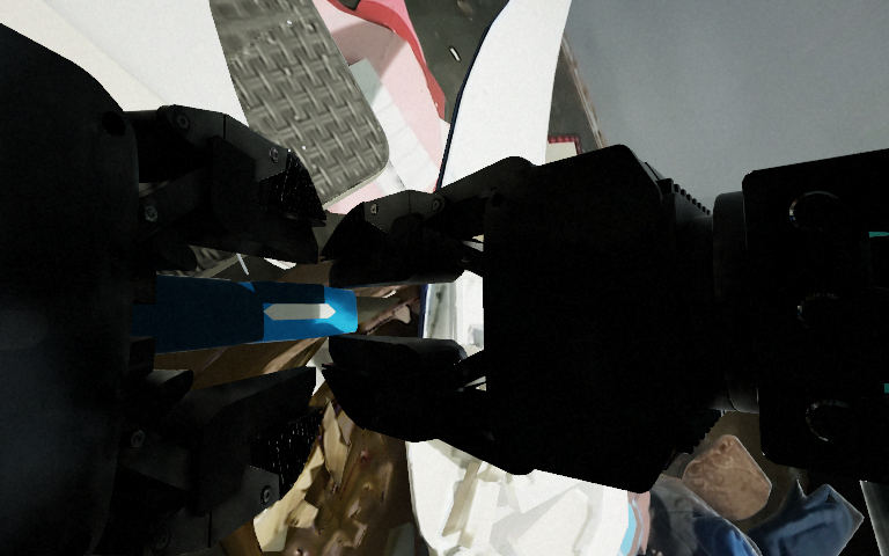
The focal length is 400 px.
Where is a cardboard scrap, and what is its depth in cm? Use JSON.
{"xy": [331, 455], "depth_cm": 37.9}
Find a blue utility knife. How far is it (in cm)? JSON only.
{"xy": [308, 312], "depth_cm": 19.2}
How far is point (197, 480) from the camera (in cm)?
10.2
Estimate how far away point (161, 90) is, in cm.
23.9
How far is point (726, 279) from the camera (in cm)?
7.8
